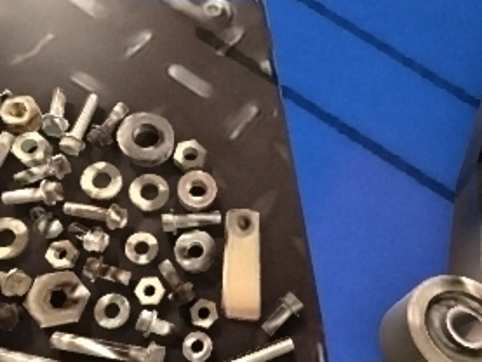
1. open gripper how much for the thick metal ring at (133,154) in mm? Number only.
24
